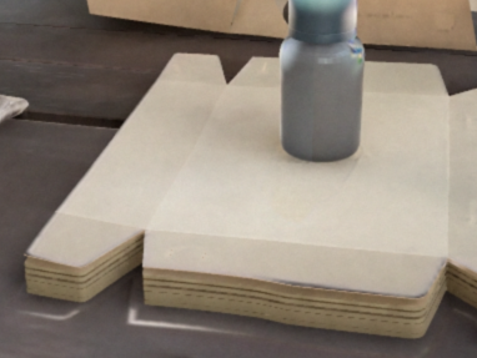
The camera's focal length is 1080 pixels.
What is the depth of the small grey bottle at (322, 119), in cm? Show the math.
True size: about 5.8 cm
Endpoints: (322, 43), (322, 162)
Size in pixels = 162 - 43 = 119 px
Depth = focal length * true size / size in pixels = 1080 * 5.8 / 119 = 52.6 cm
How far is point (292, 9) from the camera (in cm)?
50.6
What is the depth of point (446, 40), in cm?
74.3
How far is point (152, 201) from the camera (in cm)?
48.2
